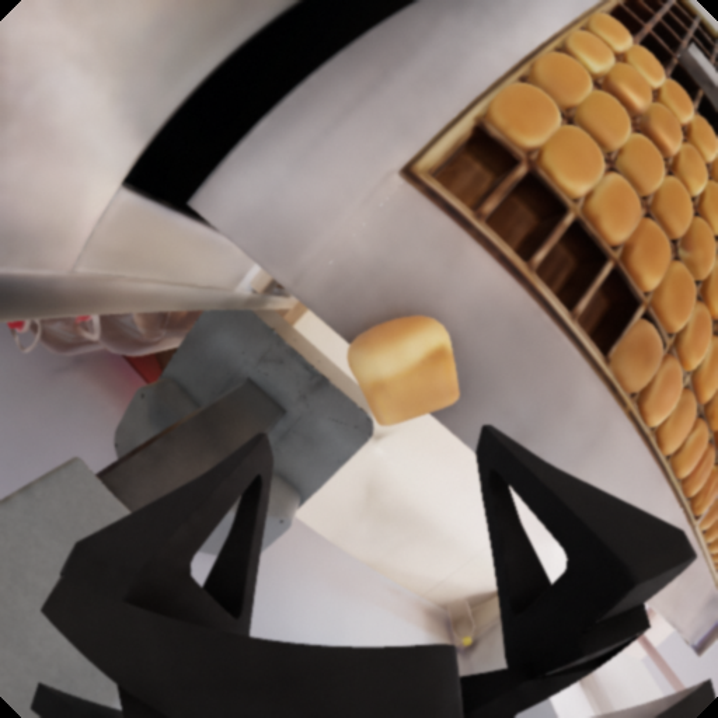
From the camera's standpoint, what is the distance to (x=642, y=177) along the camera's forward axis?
0.17m

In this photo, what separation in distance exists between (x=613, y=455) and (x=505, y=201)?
0.736ft

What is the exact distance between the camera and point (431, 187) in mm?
192

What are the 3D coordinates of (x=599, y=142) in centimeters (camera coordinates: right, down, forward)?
(18.7, -16.9, 17.9)

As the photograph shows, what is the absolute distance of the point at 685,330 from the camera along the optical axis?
0.19 metres

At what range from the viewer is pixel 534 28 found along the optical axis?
6.53 inches

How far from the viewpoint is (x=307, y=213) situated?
0.662 feet

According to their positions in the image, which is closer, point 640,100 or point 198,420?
point 640,100

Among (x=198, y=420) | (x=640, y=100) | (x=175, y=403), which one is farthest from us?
(x=175, y=403)

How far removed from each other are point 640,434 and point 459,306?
198mm

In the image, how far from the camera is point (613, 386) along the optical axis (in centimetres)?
20.6

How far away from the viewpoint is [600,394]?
0.695ft

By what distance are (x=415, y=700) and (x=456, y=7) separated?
0.38 meters

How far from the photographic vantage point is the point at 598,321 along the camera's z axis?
0.774 ft

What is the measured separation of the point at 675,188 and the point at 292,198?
12.34 inches

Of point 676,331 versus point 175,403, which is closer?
point 676,331

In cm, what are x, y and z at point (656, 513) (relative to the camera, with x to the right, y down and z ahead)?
(30.7, 15.9, 22.7)
